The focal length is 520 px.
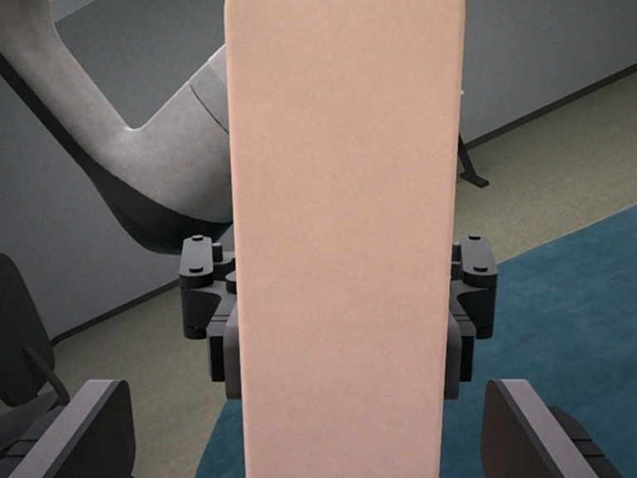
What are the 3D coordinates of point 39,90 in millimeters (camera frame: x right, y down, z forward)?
(-181, -96, 337)

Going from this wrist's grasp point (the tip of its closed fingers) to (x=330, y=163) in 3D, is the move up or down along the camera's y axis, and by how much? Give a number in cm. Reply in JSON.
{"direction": "up", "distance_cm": 5.4}

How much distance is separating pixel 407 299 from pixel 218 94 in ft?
0.86

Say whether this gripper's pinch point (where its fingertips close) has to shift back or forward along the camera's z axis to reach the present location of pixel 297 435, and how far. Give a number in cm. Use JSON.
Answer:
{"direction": "forward", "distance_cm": 2.0}

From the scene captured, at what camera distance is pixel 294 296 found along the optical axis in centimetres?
12.3

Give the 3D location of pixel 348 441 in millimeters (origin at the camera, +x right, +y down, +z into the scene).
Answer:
(8, 51, 132)

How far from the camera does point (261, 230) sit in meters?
0.12

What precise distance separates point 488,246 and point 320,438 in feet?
0.40

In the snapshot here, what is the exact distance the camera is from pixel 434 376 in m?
0.13

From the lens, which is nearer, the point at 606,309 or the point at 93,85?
the point at 93,85

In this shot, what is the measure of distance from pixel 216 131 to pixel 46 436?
0.28m

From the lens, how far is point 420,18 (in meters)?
0.11

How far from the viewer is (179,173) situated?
0.35 meters

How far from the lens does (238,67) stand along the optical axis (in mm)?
110

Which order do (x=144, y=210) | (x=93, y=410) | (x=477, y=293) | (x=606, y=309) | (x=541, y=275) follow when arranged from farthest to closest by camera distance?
(x=541, y=275)
(x=606, y=309)
(x=144, y=210)
(x=477, y=293)
(x=93, y=410)

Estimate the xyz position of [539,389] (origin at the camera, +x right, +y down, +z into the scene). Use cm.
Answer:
(18.7, 12.7, 44.0)

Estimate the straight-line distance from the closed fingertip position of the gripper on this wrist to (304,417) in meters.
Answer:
0.02

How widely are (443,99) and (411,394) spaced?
70 mm

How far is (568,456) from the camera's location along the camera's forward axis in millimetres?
82

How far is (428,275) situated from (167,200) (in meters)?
0.27

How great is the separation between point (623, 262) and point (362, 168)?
55.6 cm

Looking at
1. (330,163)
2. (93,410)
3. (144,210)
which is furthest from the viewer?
(144,210)

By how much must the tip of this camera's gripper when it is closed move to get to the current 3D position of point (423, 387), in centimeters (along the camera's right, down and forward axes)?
(2.8, -0.1, 1.6)

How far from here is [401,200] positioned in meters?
0.12

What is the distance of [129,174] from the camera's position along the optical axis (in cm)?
35.6

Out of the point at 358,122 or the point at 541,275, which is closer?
the point at 358,122

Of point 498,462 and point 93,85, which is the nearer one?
point 498,462
